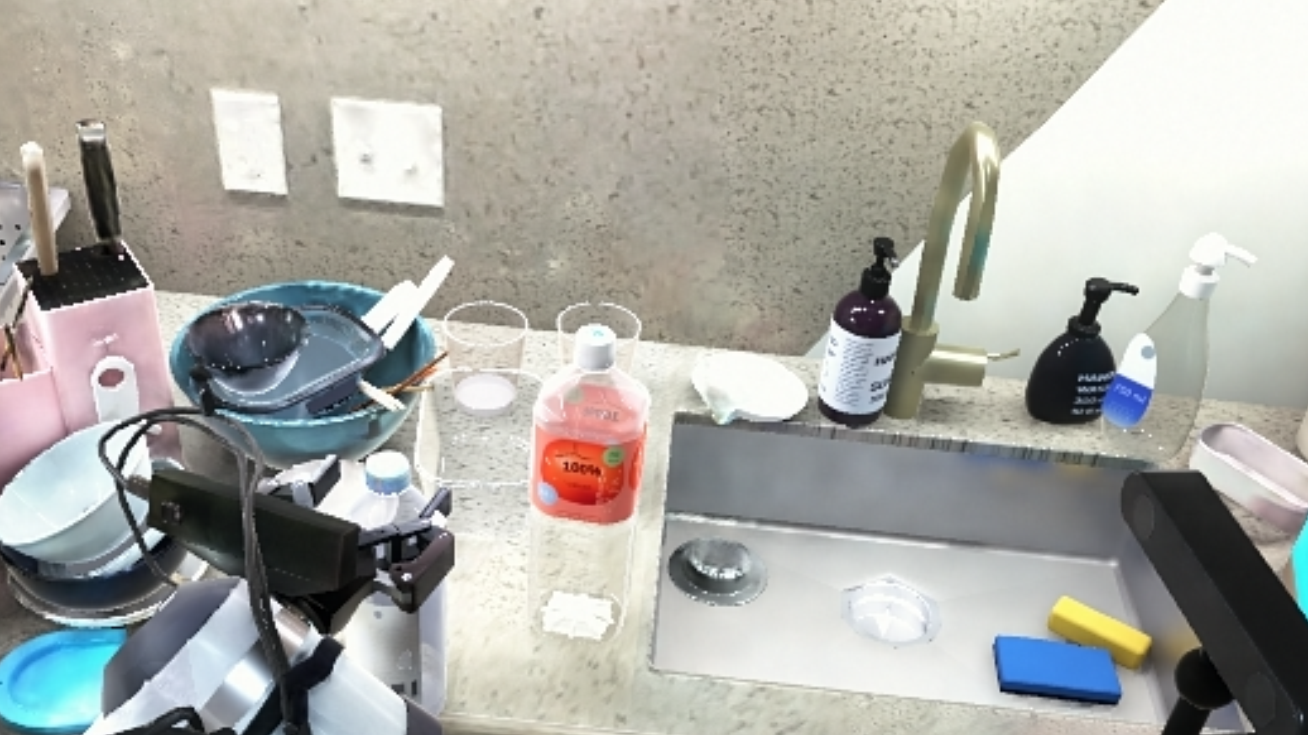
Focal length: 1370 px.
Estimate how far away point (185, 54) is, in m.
1.455
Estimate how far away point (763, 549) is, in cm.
158.8
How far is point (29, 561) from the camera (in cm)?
122.6
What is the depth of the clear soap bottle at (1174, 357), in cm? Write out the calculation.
True span ≈ 25.4 cm
Endpoints: (1129, 454), (1227, 245)
Span in the image = √((1227 − 1129)² + (454 − 245)²) = 231 px
Distance = focal length × true span ÷ span in the image = 1370 × 25.4 ÷ 231 = 150.6 cm
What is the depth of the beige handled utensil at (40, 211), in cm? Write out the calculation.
True span ≈ 12.0 cm
Endpoints: (30, 144), (51, 280)
Span in the image = √((51 − 30)² + (280 − 144)²) = 138 px
Distance = focal length × true span ÷ span in the image = 1370 × 12.0 ÷ 138 = 119.1 cm
